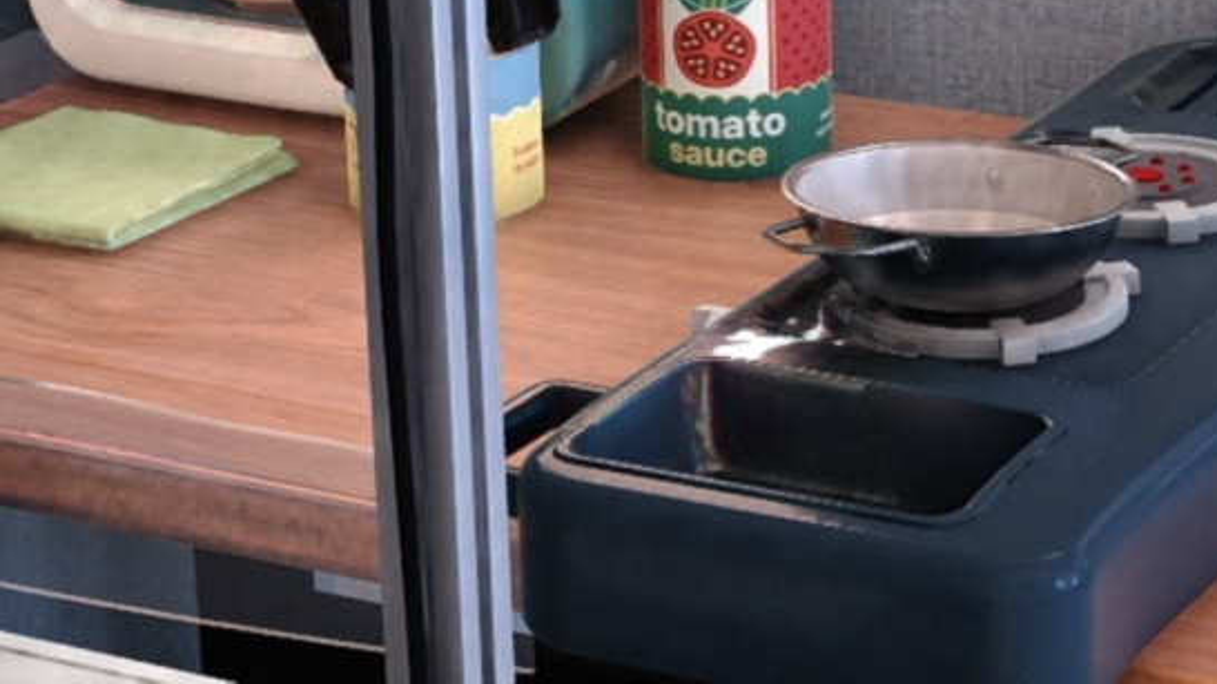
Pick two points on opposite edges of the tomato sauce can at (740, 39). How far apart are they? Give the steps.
Actual size ≈ 6.4 cm
Endpoints: (639, 42), (831, 37)
Size in the image = √((831 − 639)² + (42 − 37)²) = 192 px
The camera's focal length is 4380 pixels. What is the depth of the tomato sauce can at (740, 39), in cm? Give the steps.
Depth = focal length × actual size ÷ size in the image = 4380 × 6.4 ÷ 192 = 146.0 cm
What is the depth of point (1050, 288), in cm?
118.7
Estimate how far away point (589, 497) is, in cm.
109.0
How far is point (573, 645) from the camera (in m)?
1.10
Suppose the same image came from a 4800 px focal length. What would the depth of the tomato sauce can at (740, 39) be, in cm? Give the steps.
Depth = focal length × actual size ÷ size in the image = 4800 × 6.4 ÷ 192 = 160.0 cm
